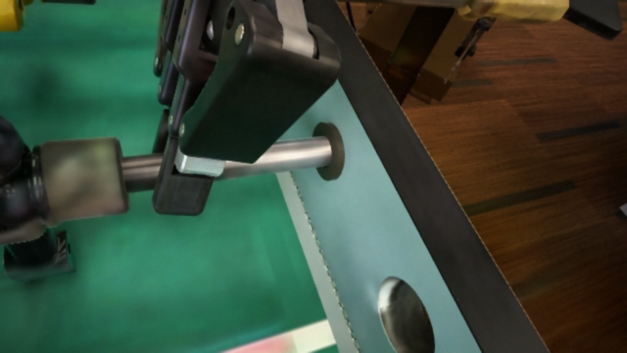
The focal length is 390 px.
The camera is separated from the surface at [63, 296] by 7.9 in.
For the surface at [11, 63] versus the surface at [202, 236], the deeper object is the surface at [11, 63].
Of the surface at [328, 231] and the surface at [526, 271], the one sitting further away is the surface at [526, 271].
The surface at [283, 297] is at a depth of 9.1 in.
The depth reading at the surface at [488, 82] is 72.6 in.
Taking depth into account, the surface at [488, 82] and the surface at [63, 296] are 77.3 in apart.
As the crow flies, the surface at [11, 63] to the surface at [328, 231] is 10.0 in.
